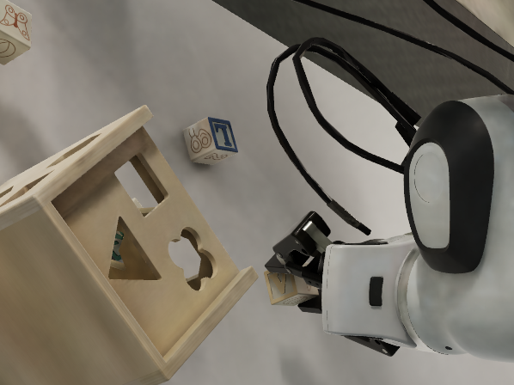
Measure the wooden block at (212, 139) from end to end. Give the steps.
Real size ≈ 4.2 cm
Edge pixels: (187, 147), (233, 134)
Size in pixels = √((233 - 187)² + (147 - 134)²) = 48 px
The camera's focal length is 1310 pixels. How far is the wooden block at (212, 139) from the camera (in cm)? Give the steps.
Depth = focal length × real size / size in pixels = 1310 × 4.2 / 48 = 114.6 cm
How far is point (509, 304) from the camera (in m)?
0.830
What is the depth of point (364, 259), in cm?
91.0
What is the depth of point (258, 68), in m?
1.260
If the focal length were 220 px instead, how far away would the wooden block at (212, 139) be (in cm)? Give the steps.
Depth = focal length × real size / size in pixels = 220 × 4.2 / 48 = 19.2 cm
